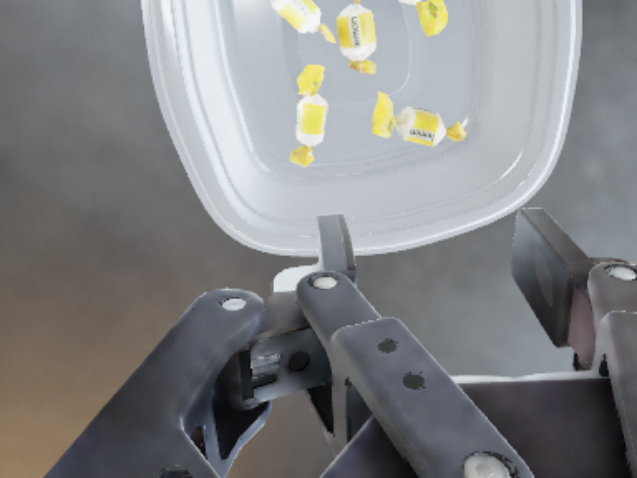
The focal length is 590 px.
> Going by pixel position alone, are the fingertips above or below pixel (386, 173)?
The fingertips appear below pixel (386, 173) in the image.
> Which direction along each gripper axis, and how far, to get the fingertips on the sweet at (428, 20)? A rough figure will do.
You'd move 1 in to the right, 2 in up and 5 in forward.
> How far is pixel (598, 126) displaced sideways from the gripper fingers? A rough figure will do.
From here, 5 in to the right.
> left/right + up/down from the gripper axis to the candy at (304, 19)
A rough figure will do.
Shift it 1 in to the left and 2 in up.
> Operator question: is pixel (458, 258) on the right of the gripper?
Yes.
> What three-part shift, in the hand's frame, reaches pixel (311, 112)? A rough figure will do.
That's 1 in to the left, 0 in up and 5 in forward.
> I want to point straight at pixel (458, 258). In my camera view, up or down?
It has to go down to point at pixel (458, 258).
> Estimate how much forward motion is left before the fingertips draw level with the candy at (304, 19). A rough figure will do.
Roughly 5 in.
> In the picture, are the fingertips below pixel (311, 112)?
Yes.
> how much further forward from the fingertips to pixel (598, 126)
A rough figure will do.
Around 6 in forward.
